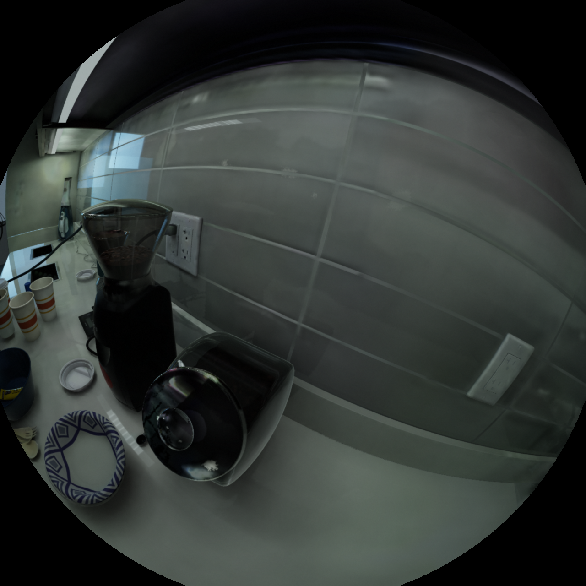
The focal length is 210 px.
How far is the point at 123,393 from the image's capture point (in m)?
0.252

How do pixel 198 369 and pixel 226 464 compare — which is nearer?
pixel 226 464

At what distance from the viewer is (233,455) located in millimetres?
156

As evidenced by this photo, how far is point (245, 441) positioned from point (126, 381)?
0.748ft

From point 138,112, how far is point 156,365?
0.724 m

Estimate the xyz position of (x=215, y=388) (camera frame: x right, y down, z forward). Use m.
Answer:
(-0.075, 0.093, 0.187)

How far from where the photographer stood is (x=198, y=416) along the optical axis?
0.171 meters

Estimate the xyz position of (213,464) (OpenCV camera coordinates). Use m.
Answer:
(-0.077, 0.166, 0.151)

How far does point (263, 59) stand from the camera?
192mm

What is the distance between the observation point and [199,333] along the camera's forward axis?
16.41 inches

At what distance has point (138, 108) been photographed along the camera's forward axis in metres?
0.336

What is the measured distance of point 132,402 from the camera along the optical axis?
263 millimetres

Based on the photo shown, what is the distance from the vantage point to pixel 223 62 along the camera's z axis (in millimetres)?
195

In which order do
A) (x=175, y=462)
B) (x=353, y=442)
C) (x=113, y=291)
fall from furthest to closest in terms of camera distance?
(x=353, y=442) → (x=113, y=291) → (x=175, y=462)

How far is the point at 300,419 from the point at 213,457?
242 millimetres

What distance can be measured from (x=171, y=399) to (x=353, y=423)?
289mm

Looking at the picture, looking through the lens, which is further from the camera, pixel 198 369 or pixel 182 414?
pixel 198 369
